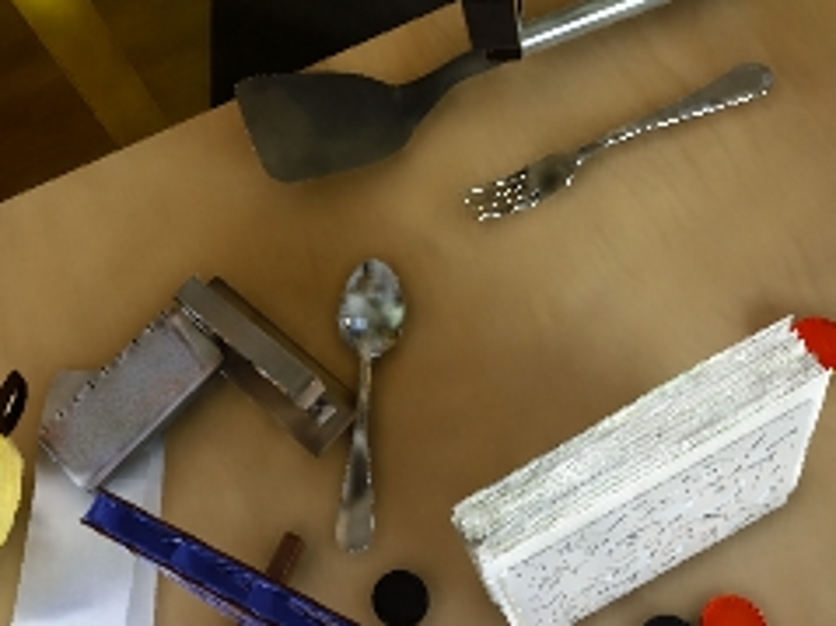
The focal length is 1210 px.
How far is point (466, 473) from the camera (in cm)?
69.6
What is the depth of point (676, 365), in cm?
69.3
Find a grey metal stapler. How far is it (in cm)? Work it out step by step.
Pixel: (334, 407)
Edge pixels: (182, 285), (342, 432)
Size in pixels = √((342 − 182)² + (432 − 285)²) = 217 px
Actual size ≈ 13.4 cm
Distance = focal length × actual size ÷ size in pixels = 1210 × 13.4 ÷ 217 = 74.7 cm
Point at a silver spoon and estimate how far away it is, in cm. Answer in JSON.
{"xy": [369, 319], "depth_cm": 75.5}
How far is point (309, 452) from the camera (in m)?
0.72
